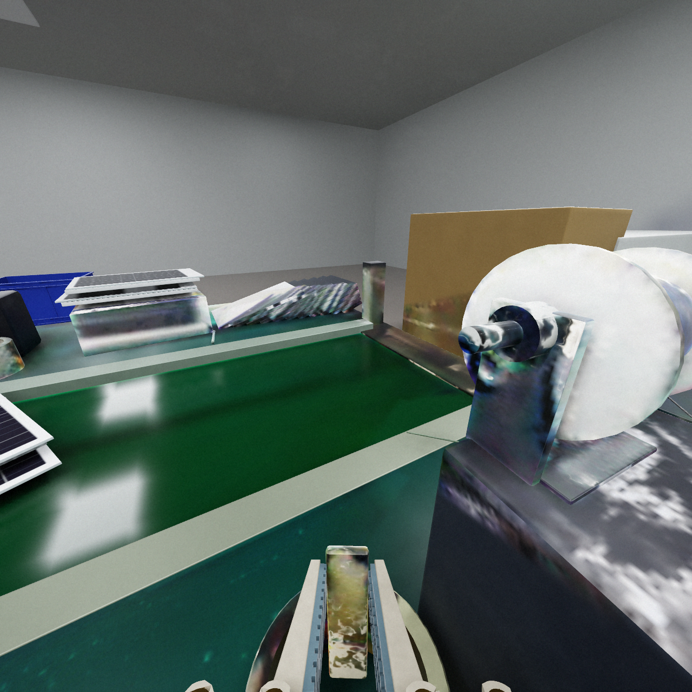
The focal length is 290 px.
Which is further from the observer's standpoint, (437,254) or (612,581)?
(437,254)

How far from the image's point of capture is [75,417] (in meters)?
0.45

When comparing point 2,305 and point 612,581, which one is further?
point 2,305

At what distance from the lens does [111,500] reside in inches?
12.28

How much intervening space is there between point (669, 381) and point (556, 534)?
0.05m

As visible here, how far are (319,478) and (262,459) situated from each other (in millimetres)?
94

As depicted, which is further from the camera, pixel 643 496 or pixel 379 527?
pixel 379 527

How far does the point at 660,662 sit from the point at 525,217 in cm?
163.7

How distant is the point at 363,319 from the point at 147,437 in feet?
1.89

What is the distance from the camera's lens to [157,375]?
0.57 m

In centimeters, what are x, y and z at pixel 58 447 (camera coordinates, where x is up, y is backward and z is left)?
(-13.6, -38.7, 38.6)

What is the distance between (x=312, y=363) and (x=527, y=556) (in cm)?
54.5

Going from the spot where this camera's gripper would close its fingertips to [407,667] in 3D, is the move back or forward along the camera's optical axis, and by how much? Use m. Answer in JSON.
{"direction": "back", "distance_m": 0.044}

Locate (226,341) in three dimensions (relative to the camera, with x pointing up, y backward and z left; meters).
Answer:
(0.011, -0.683, 0.283)

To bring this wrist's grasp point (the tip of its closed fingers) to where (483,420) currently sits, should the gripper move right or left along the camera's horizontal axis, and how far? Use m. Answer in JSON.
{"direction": "right", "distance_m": 0.055}

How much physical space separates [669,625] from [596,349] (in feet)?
0.22

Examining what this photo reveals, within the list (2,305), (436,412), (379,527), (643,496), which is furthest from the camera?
(2,305)

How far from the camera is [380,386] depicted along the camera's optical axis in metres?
0.53

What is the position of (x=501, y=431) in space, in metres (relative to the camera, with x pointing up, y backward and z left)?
(-0.033, -0.110, -0.059)

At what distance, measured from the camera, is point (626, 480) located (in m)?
0.10

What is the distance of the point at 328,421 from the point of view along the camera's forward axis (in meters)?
0.43

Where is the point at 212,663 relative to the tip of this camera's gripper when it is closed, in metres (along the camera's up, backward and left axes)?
(-0.093, -0.054, 0.085)

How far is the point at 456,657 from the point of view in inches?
5.45

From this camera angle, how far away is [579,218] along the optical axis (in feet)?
4.05

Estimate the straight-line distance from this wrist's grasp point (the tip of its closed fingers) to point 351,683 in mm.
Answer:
106

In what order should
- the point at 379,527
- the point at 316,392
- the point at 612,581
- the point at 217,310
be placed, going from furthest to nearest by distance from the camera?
the point at 217,310 > the point at 316,392 > the point at 379,527 > the point at 612,581

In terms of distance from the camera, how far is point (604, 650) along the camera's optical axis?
0.07m
